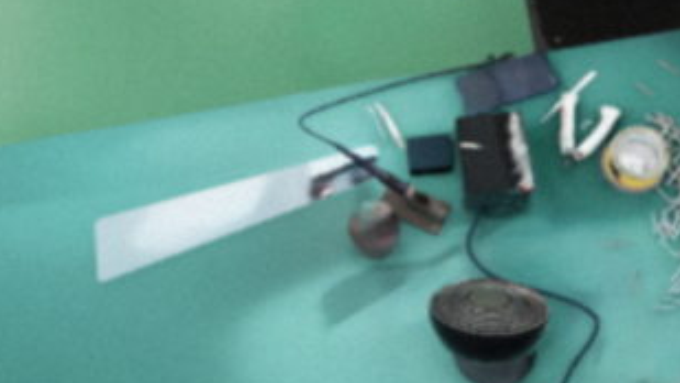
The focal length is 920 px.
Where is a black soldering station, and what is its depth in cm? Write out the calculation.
Pixel: (480, 170)
Endpoints: (486, 114), (499, 206)
Size in the image = √((499 − 486)² + (206 − 114)²) = 93 px
True size ≈ 15.6 cm
Distance = focal length × true size / size in the image = 920 × 15.6 / 93 = 154.3 cm
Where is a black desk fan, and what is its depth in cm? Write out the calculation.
Pixel: (485, 320)
Endpoints: (429, 308), (536, 349)
Size in the image = √((536 − 429)² + (349 − 308)²) = 115 px
True size ≈ 17.6 cm
Distance = focal length × true size / size in the image = 920 × 17.6 / 115 = 140.8 cm
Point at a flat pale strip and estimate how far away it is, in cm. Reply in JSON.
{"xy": [262, 199], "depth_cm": 164.0}
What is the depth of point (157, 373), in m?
1.555
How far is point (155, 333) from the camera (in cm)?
158.0
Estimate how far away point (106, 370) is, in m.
1.567
